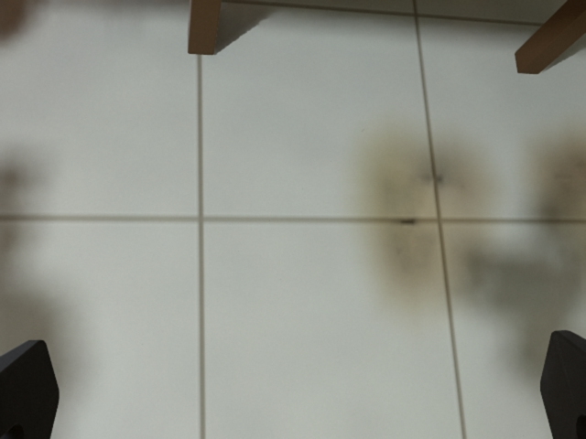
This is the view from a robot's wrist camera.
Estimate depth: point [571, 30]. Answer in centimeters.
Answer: 94.6 centimeters
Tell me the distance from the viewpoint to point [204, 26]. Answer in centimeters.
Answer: 89.1 centimeters
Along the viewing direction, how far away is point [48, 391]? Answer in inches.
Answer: 4.4 inches
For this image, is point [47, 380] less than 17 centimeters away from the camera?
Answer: Yes
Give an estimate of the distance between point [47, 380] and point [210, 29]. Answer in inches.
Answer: 33.2 inches
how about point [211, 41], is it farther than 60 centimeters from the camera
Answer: Yes
